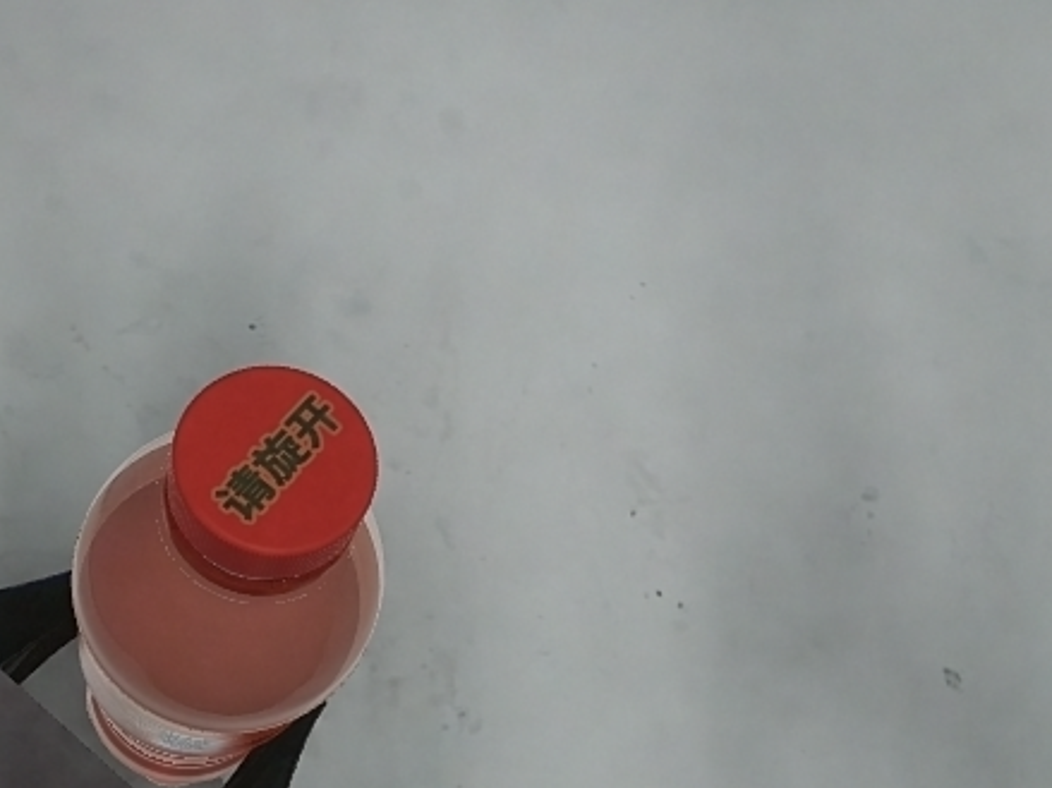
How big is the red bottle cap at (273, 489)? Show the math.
Actual size ≈ 3.1 cm
Edge pixels: (273, 367), (273, 579)
Apparent size = 579 - 367 = 212 px
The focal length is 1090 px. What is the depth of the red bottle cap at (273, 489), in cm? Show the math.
Depth = focal length × actual size / apparent size = 1090 × 3.1 / 212 = 15.9 cm
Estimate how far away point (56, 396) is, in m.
0.428
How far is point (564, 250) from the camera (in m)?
0.497
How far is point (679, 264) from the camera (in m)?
0.507
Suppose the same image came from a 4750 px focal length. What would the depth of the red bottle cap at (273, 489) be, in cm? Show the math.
Depth = focal length × actual size / apparent size = 4750 × 3.1 / 212 = 69.5 cm
